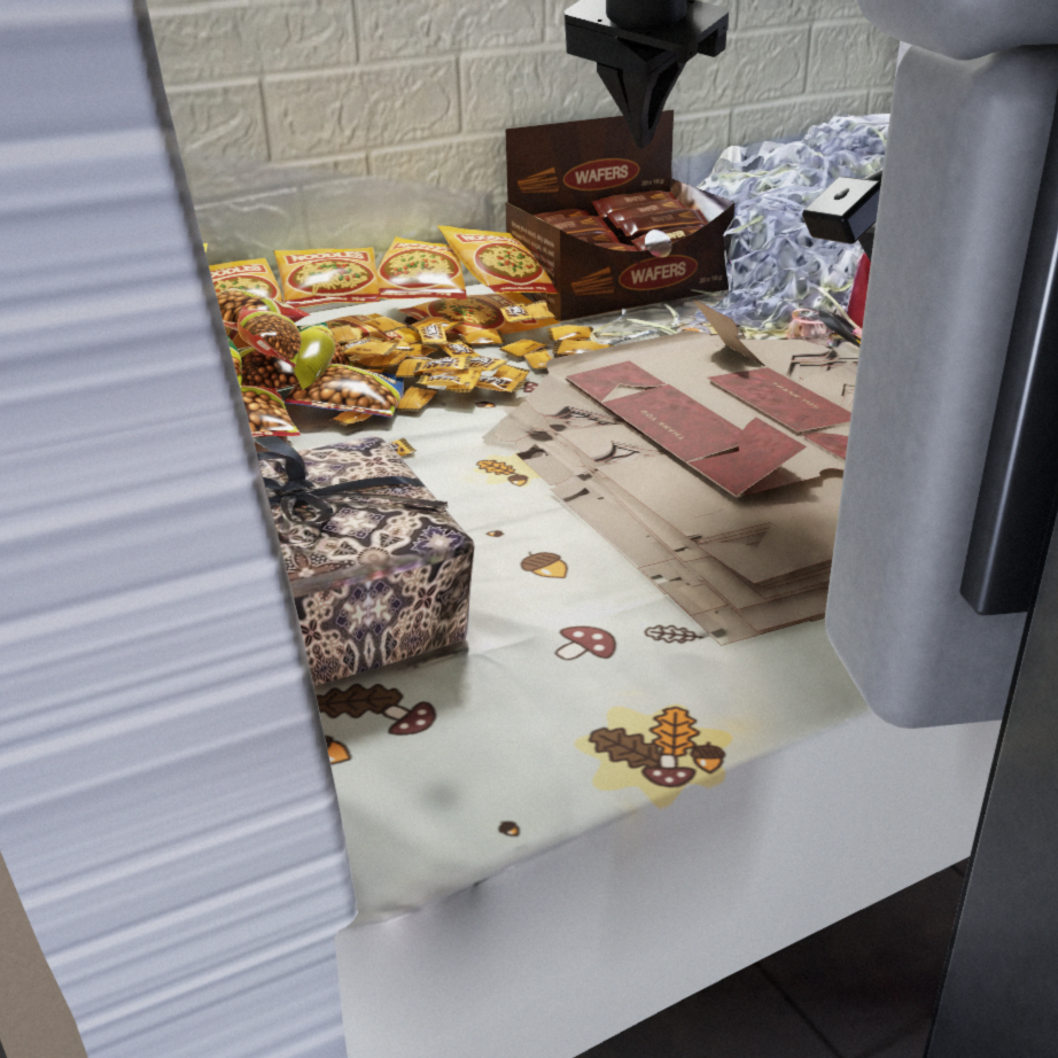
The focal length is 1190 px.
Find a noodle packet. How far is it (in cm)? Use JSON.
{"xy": [405, 278], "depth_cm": 122.1}
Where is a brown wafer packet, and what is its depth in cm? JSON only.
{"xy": [681, 217], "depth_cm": 133.5}
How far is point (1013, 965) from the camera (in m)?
0.49
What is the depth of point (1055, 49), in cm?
39.7
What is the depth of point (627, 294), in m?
1.30
